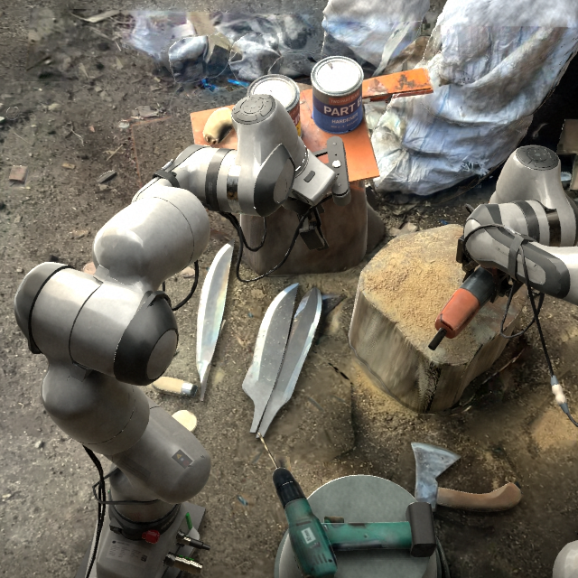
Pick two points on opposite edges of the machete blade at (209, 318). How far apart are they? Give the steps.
Real span ≈ 4.9 cm
Edges: (197, 316), (221, 320)
Span in the image = √((221 - 197)² + (320 - 316)²) = 24 px
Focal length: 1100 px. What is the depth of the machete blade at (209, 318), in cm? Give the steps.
Depth = focal length · real span / span in the image = 1100 · 4.9 / 24 = 224.6 cm
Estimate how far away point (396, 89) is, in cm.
218.7
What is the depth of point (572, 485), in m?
2.047
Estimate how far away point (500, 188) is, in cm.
177.8
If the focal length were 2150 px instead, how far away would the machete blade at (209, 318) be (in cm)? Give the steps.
Depth = focal length · real span / span in the image = 2150 · 4.9 / 24 = 439.0 cm
